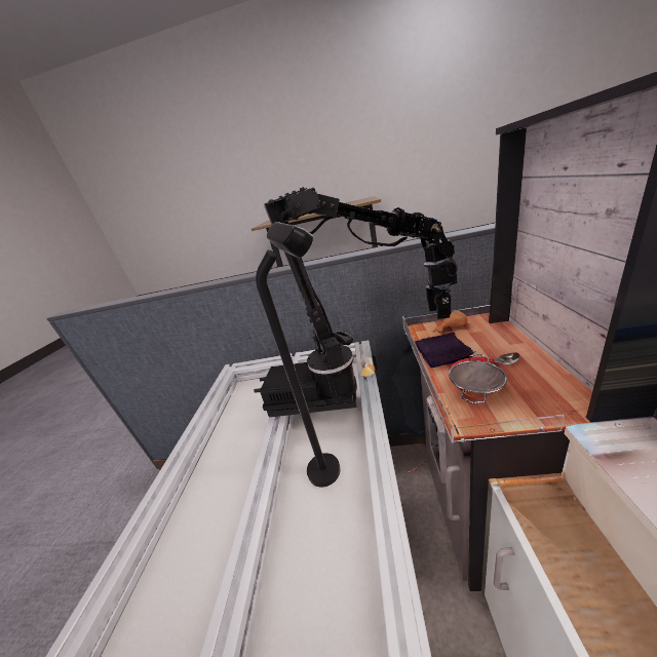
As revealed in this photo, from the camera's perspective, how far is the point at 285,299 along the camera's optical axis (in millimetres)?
849

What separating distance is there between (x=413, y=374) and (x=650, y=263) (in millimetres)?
680

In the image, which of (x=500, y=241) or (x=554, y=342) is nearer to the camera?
(x=554, y=342)

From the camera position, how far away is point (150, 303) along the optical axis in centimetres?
88.0

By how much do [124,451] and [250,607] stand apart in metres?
1.433

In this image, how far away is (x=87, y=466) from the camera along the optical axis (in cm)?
136.9

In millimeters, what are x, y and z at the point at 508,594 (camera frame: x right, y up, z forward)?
(318, -471, 497)

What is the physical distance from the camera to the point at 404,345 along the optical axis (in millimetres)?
901

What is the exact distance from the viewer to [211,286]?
0.841m

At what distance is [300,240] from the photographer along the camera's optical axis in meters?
0.289

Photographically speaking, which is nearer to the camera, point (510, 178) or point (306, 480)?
point (306, 480)

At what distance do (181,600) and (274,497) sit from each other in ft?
0.538

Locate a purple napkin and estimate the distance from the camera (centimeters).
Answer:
[440,350], 64.4 centimeters

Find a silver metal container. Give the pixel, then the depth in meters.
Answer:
[479, 374], 0.553 meters

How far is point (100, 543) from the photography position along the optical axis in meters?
1.007

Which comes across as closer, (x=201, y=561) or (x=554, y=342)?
(x=201, y=561)

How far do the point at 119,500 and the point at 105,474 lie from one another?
0.226 meters

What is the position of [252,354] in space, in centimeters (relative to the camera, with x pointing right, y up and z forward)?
(-25.8, -8.8, 94.9)

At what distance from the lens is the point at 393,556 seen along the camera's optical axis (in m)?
0.338
